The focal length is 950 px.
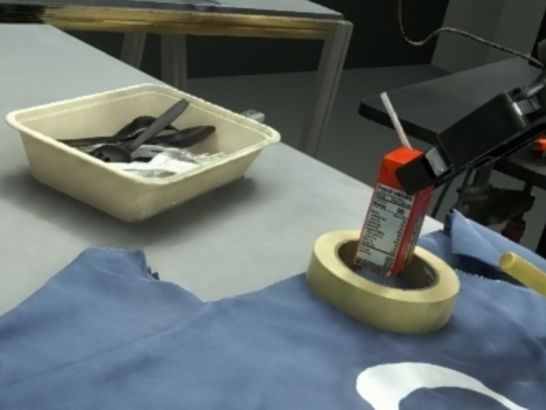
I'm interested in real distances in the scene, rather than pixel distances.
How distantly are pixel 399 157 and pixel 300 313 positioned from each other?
130 millimetres

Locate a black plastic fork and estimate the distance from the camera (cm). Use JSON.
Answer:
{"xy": [120, 155], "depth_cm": 77.3}

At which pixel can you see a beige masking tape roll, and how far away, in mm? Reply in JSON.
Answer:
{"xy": [335, 263], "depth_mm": 685}

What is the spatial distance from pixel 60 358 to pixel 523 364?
0.322 m

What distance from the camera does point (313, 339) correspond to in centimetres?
62.6

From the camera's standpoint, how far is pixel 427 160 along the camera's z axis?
2.141 ft

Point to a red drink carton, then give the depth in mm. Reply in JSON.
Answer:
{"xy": [403, 213], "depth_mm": 667}

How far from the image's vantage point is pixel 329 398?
56.8 cm

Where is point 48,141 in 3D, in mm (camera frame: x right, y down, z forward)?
(-168, -48, 719)

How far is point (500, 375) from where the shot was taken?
64.1cm

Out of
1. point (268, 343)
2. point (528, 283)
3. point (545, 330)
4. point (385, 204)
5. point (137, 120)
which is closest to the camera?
point (528, 283)

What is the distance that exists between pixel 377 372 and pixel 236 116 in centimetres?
35.8

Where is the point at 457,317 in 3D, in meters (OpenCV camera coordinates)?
(0.139, 0.085, 0.708)

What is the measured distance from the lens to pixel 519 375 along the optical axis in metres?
0.648

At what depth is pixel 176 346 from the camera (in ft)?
1.906

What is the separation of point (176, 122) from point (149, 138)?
0.088 meters

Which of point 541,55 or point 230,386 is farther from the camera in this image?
point 541,55

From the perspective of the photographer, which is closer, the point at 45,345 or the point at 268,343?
the point at 45,345

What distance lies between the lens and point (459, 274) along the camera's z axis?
0.778 m

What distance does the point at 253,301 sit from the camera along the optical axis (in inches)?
25.68
